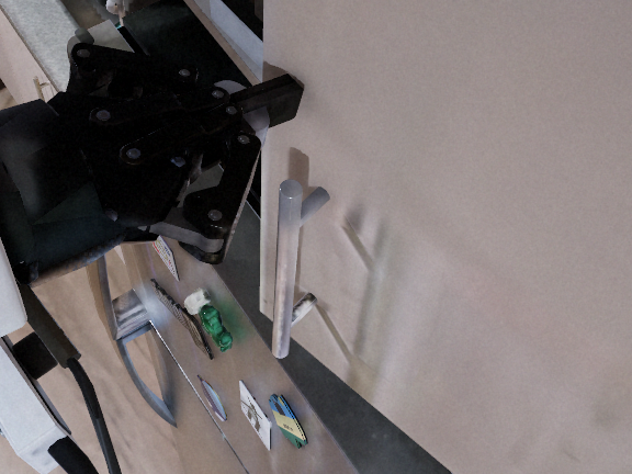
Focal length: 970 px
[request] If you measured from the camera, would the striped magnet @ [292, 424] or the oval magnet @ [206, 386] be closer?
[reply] the striped magnet
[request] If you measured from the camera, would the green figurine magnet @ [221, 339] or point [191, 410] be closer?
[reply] the green figurine magnet @ [221, 339]
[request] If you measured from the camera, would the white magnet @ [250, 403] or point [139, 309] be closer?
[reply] the white magnet @ [250, 403]
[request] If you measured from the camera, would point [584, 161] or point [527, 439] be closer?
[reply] point [584, 161]
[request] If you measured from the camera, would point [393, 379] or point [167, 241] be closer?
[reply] point [393, 379]
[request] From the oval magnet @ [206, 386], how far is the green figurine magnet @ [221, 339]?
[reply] 305 millimeters
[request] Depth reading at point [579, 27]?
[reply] 330 millimeters
